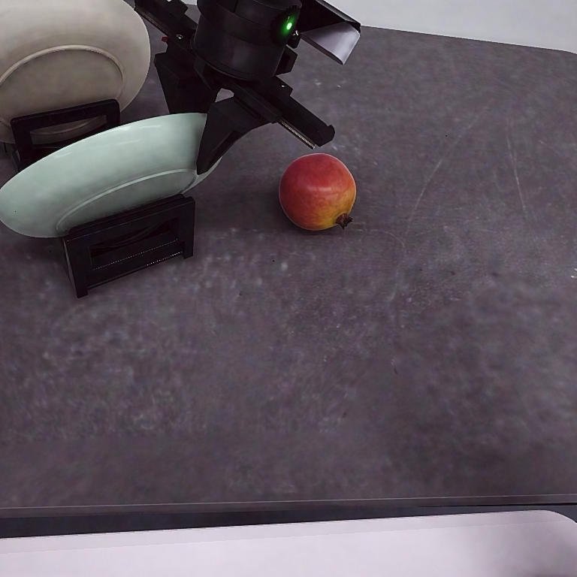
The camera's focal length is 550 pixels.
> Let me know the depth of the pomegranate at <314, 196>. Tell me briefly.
The pomegranate at <314, 196> sits about 528 mm away.
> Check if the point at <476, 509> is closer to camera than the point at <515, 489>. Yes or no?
no
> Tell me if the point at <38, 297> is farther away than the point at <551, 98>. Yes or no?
no
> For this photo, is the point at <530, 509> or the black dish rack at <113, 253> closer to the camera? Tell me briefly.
The black dish rack at <113, 253> is nearer the lens.
